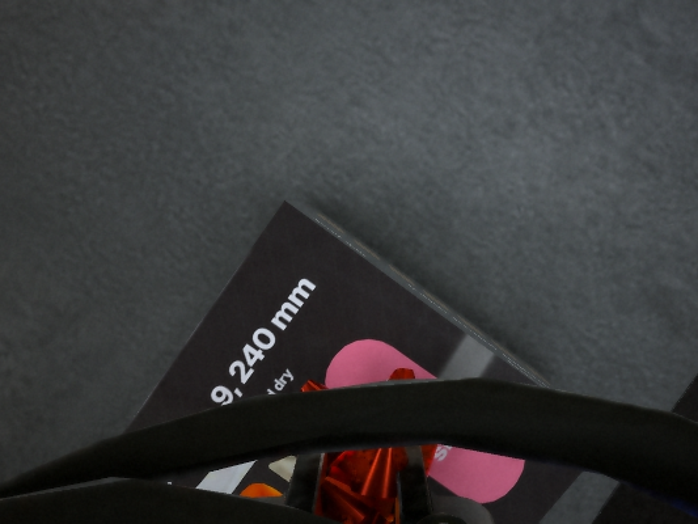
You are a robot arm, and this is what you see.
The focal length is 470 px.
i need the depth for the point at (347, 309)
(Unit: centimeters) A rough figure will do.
15cm.
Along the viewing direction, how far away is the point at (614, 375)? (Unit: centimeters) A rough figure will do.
20cm.
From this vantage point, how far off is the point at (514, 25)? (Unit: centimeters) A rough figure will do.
18cm.
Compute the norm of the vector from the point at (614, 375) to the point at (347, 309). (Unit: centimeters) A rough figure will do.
13cm.
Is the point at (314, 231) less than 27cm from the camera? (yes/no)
Yes.
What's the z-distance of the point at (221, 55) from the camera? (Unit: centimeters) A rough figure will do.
19cm.
